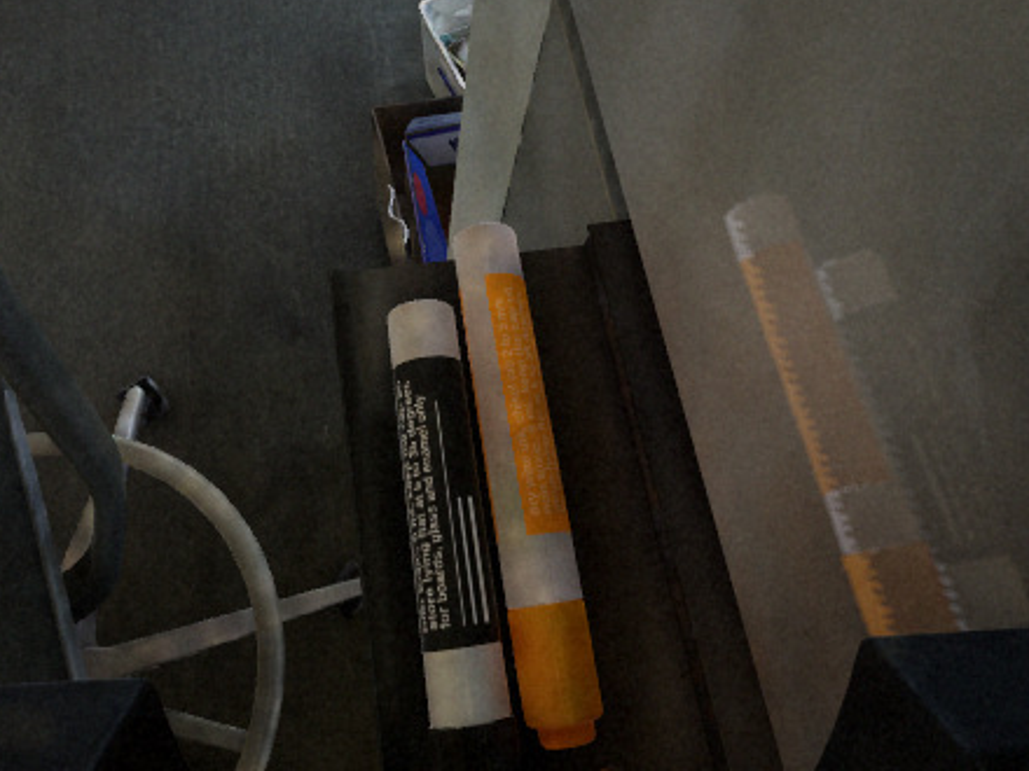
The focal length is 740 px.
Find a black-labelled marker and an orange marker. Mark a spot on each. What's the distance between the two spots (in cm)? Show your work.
Black-labelled marker: at (452, 550), depth ≈ 15.6 cm
Orange marker: at (527, 519), depth ≈ 16.0 cm
Difference across the image ≈ 1.7 cm
Depth difference = 16.0 − 15.6 = 0.4 cm
Total distance = √(difference across the image² + depth difference²) = √(1.7² + 0.4²) = 1.7 cm
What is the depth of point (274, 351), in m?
1.120
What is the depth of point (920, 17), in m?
0.090
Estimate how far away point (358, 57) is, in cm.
134.6
